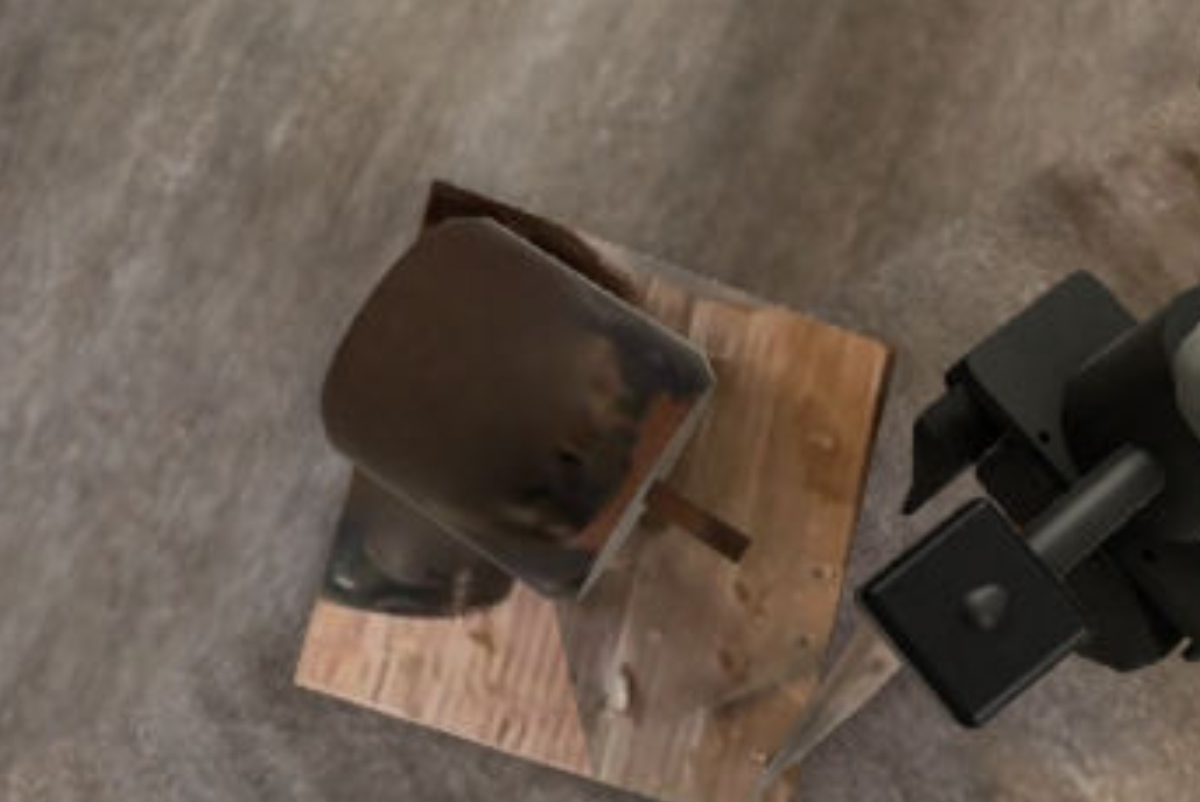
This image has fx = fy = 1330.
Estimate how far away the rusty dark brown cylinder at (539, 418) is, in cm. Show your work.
Real size: about 15.0 cm
Edges: (364, 301), (741, 553)
Size in pixels = sqrt((741 - 364)^2 + (553 - 301)^2) = 453 px
Depth = focal length * real size / size in pixels = 1330 * 15.0 / 453 = 44.0 cm
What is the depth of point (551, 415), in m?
0.414
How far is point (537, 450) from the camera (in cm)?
41.3
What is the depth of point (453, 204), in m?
0.545
